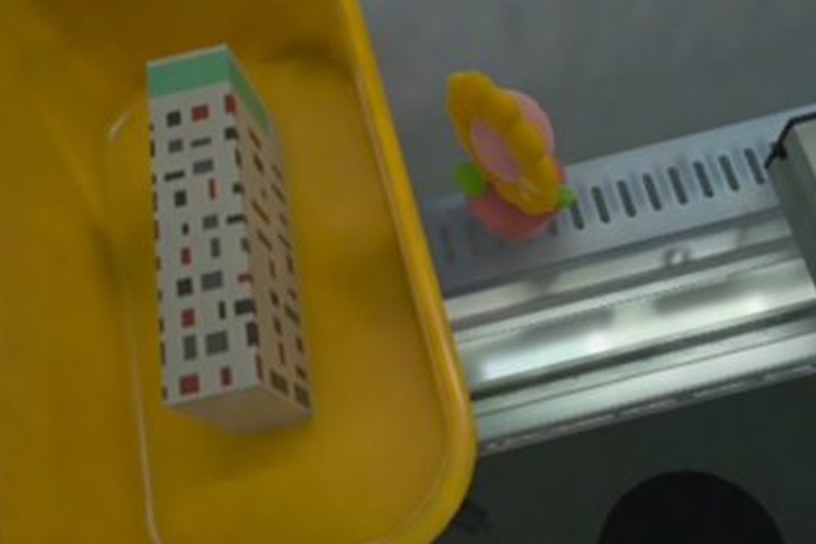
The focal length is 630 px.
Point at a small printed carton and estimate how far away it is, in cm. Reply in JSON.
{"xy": [207, 266], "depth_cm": 20.3}
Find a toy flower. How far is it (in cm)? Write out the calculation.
Position in the image: (536, 192)
Edge pixels: (473, 70), (532, 235)
Apparent span = √((532 − 473)² + (235 − 70)²) = 175 px
Actual span ≈ 6.3 cm
Depth = focal length × actual span ÷ apparent span = 630 × 6.3 ÷ 175 = 22.7 cm
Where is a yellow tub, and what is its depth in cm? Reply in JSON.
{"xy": [91, 468], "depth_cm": 21.2}
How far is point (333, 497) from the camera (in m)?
0.227
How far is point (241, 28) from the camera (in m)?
0.272
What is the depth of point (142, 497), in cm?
23.0
